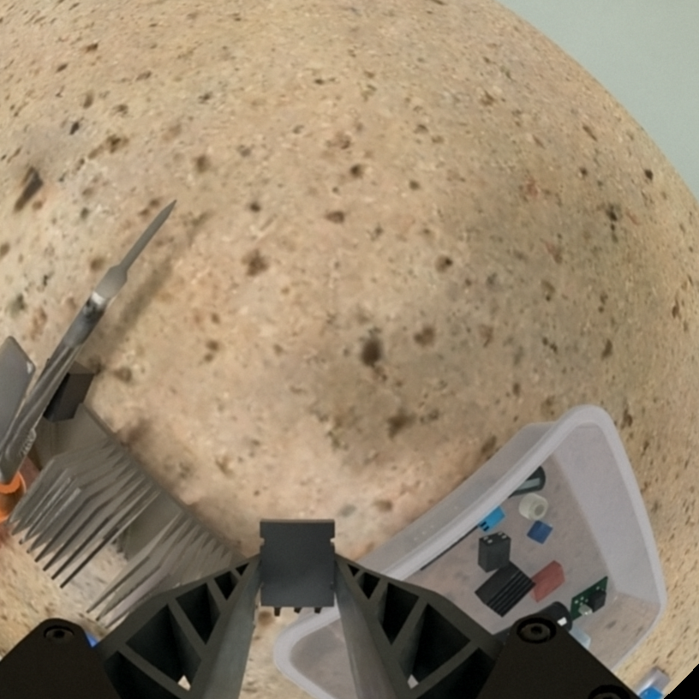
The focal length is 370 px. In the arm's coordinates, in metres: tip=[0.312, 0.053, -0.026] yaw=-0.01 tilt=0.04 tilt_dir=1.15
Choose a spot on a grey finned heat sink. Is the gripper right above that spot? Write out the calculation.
Grey finned heat sink: pixel (88, 490)
Spot straight below the gripper: (295, 492)
Gap right in the picture: about -0.075 m
Gap up in the picture: about 0.006 m
Picture right, in the arm's axes = (cos(yaw), sin(yaw)) = (cos(-0.01), sin(-0.01)) = (1.000, -0.010)
Picture up, in the arm's axes = (-sin(yaw), cos(yaw)) = (0.010, 1.000)
Move = gap right * picture right + gap up * picture up = -0.075 * (1.000, -0.010) + 0.006 * (0.010, 1.000) = (-0.075, 0.007) m
Target = tip + move = (0.312, 0.053) + (-0.075, 0.007) = (0.237, 0.060) m
Distance to move = sqrt((-0.075)^2 + 0.007^2) = 0.075 m
Lined up (within 0.02 m)? 0.075 >= 0.02, so no
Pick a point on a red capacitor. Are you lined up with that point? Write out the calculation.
Red capacitor: pixel (549, 576)
Spot straight below the gripper: (295, 492)
Gap right in the picture: about 0.131 m
Gap up in the picture: about -0.064 m
Picture right, in the arm's axes = (cos(yaw), sin(yaw)) = (cos(-0.01), sin(-0.01)) = (1.000, -0.010)
Picture up, in the arm's axes = (-sin(yaw), cos(yaw)) = (0.010, 1.000)
Move = gap right * picture right + gap up * picture up = 0.131 * (1.000, -0.010) + (-0.064) * (0.010, 1.000) = (0.130, -0.065) m
Target = tip + move = (0.312, 0.053) + (0.130, -0.065) = (0.442, -0.012) m
Distance to move = sqrt(0.130^2 + (-0.065)^2) = 0.145 m
Lined up (within 0.02 m)? 0.145 >= 0.02, so no
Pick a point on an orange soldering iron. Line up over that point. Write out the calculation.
Orange soldering iron: pixel (92, 312)
Spot straight below the gripper: (295, 492)
Gap right in the picture: about -0.077 m
Gap up in the picture: about 0.072 m
Picture right, in the arm's axes = (cos(yaw), sin(yaw)) = (cos(-0.01), sin(-0.01)) = (1.000, -0.010)
Picture up, in the arm's axes = (-sin(yaw), cos(yaw)) = (0.010, 1.000)
Move = gap right * picture right + gap up * picture up = -0.077 * (1.000, -0.010) + 0.072 * (0.010, 1.000) = (-0.076, 0.073) m
Target = tip + move = (0.312, 0.053) + (-0.076, 0.073) = (0.236, 0.126) m
Distance to move = sqrt((-0.076)^2 + 0.073^2) = 0.105 m
Lined up to begin with (within 0.02 m)? 0.105 >= 0.02, so no
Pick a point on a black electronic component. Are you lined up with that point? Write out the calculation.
Black electronic component: pixel (491, 558)
Spot straight below the gripper: (295, 492)
Gap right in the picture: about 0.089 m
Gap up in the picture: about -0.039 m
Picture right, in the arm's axes = (cos(yaw), sin(yaw)) = (cos(-0.01), sin(-0.01)) = (1.000, -0.010)
Picture up, in the arm's axes = (-sin(yaw), cos(yaw)) = (0.010, 1.000)
Move = gap right * picture right + gap up * picture up = 0.089 * (1.000, -0.010) + (-0.039) * (0.010, 1.000) = (0.089, -0.040) m
Target = tip + move = (0.312, 0.053) + (0.089, -0.040) = (0.401, 0.013) m
Distance to move = sqrt(0.089^2 + (-0.040)^2) = 0.098 m
Lined up (within 0.02 m)? 0.098 >= 0.02, so no
